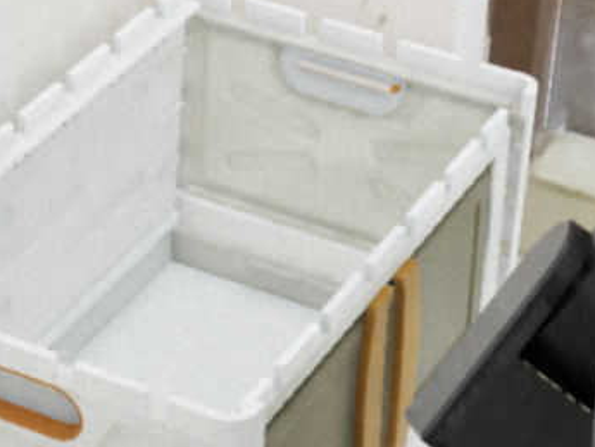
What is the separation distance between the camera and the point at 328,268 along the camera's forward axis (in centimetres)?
204.2

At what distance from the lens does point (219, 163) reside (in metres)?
2.057

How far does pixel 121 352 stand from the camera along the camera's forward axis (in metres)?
2.001

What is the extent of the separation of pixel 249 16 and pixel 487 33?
24.7cm

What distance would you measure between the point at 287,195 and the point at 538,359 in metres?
0.644

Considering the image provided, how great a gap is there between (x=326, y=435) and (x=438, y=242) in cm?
19.7

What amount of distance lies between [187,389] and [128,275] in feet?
0.451

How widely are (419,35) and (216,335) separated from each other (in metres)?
0.323

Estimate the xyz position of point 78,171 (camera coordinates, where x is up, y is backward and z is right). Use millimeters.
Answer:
(42, -1873, -179)

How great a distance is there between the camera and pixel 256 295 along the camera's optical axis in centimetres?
208.1

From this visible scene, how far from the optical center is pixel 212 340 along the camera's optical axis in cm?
202.2

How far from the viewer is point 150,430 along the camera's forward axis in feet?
4.977

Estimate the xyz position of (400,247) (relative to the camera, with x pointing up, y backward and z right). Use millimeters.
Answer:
(-18, -1706, 77)

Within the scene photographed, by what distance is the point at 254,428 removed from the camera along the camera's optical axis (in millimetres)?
1494

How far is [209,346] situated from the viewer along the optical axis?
201.5 centimetres

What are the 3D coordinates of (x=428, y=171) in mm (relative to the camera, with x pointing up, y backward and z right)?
(44, -1954, 112)

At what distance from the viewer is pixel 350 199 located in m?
2.007
